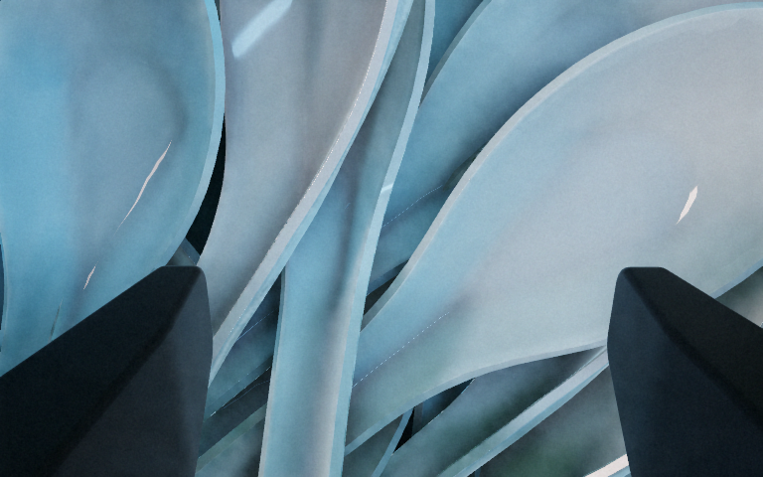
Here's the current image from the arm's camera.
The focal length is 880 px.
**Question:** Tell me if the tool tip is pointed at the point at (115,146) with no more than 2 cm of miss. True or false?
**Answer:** false

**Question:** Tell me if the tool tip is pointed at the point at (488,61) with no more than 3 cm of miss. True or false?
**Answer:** true

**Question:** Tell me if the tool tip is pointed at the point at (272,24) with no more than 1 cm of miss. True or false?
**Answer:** false

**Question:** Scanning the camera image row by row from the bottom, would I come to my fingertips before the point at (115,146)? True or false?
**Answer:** True.

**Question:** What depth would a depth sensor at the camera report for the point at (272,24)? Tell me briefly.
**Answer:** Around 14.0 cm.

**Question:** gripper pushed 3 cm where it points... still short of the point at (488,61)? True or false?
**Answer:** true

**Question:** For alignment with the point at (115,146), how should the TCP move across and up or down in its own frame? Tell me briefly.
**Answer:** Go 4.8 cm to the left and 1.0 cm down.

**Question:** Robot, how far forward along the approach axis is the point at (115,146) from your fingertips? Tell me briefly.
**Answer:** 6.4 cm or so.

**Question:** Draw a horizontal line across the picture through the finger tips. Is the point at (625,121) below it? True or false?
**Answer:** False.

